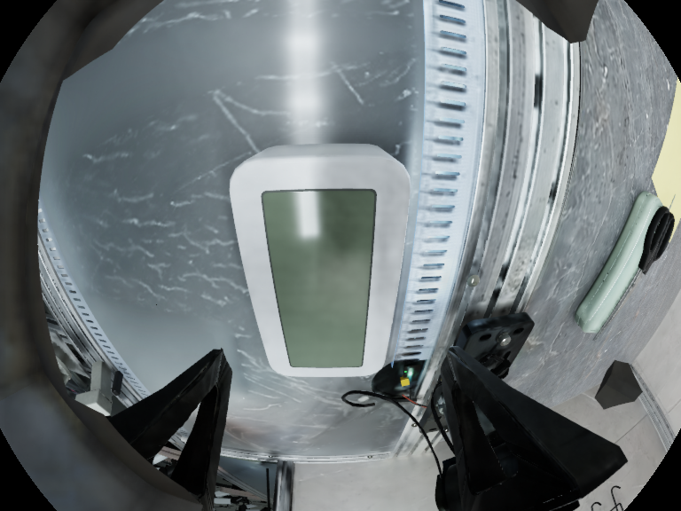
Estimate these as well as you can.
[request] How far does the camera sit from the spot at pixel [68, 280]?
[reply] approx. 17.7 centimetres
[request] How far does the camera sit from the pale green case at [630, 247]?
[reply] approx. 15.0 centimetres
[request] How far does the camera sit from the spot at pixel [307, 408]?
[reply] approx. 27.1 centimetres
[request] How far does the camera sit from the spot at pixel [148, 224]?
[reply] approx. 15.1 centimetres
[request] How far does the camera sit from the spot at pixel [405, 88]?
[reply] approx. 11.7 centimetres
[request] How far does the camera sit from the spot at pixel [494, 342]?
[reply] approx. 18.5 centimetres
